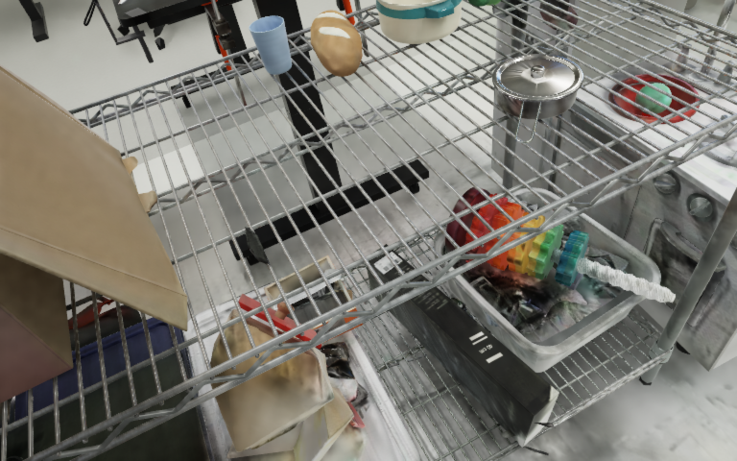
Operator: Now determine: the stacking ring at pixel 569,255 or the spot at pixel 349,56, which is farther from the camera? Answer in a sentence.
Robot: Of the two, the stacking ring at pixel 569,255 and the spot at pixel 349,56, the farther is the stacking ring at pixel 569,255.
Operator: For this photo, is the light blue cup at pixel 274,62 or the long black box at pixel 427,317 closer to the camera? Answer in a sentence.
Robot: Of the light blue cup at pixel 274,62 and the long black box at pixel 427,317, the one in front from the camera's view is the light blue cup.
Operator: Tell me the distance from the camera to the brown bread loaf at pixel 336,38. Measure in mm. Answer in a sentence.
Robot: The range from the camera to the brown bread loaf at pixel 336,38 is 684 millimeters.
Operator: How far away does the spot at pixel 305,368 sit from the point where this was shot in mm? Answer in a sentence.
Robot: Looking through the camera, the spot at pixel 305,368 is about 628 millimeters away.
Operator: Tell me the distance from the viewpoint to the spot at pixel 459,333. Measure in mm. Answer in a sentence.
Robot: The range from the camera to the spot at pixel 459,333 is 933 millimeters.
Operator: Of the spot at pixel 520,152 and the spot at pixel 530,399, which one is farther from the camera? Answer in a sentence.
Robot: Checking the spot at pixel 530,399 against the spot at pixel 520,152, the farther from the camera turns out to be the spot at pixel 520,152.
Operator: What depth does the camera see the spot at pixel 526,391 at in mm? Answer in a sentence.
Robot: The spot at pixel 526,391 has a depth from the camera of 842 millimeters.
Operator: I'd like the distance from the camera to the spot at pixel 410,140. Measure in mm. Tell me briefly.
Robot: The spot at pixel 410,140 sits 1784 millimeters from the camera.
